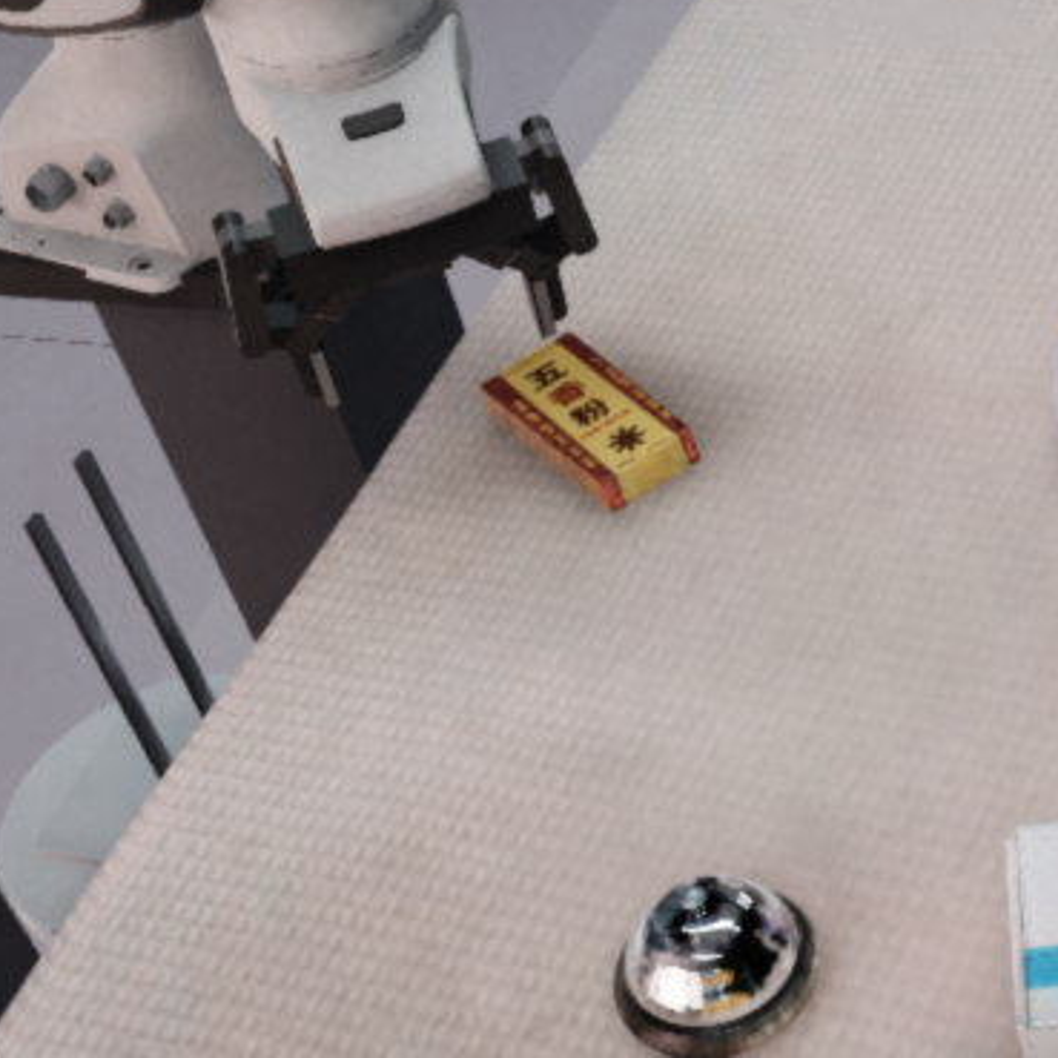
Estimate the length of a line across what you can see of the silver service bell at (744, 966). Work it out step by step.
True size: about 8.3 cm
Opposite edges: (613, 966), (819, 966)
Size in pixels = 819 - 613 = 206 px
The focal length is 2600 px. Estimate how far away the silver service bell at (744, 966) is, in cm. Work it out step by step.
Distance from the camera = focal length * true size / size in pixels = 2600 * 8.3 / 206 = 104.8 cm
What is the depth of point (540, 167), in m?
1.003
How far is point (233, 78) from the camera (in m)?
0.914
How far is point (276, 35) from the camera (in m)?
0.882
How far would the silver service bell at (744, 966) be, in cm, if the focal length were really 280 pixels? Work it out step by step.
Distance from the camera = focal length * true size / size in pixels = 280 * 8.3 / 206 = 11.3 cm
